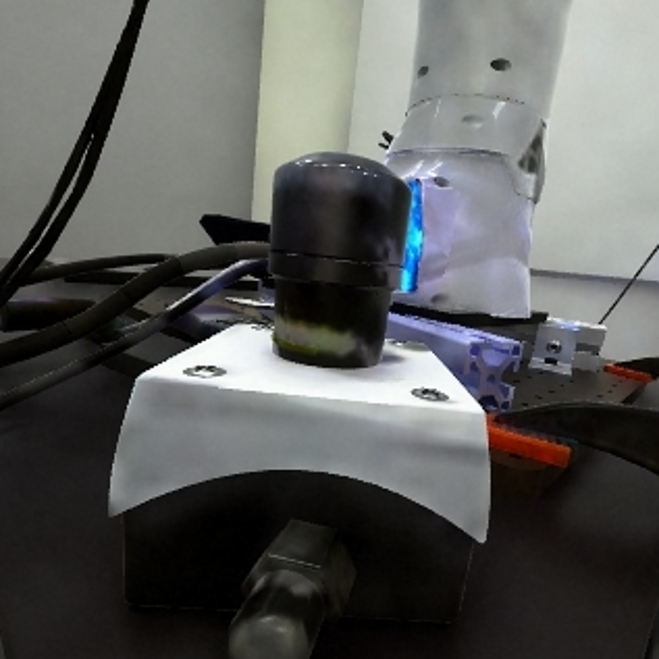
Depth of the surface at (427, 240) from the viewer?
269 millimeters

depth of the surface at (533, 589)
99 millimeters

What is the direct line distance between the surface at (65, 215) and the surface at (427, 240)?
195 millimeters

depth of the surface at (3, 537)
115 millimeters

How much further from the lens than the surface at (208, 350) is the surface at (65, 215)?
79 millimeters

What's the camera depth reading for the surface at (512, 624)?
88 millimeters

